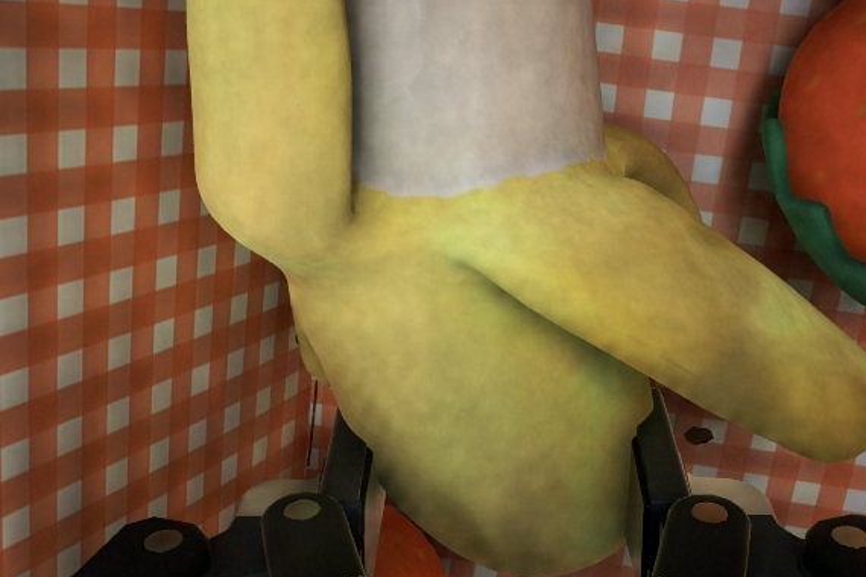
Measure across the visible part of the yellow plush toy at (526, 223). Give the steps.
Actual span ~ 7.4 cm
Edge pixels: (305, 365), (654, 142)
Apparent span = sqrt((654 - 305)**2 + (365 - 142)**2) = 414 px
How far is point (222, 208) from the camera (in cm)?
14.7
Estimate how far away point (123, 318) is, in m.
0.165
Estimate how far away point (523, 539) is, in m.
0.174
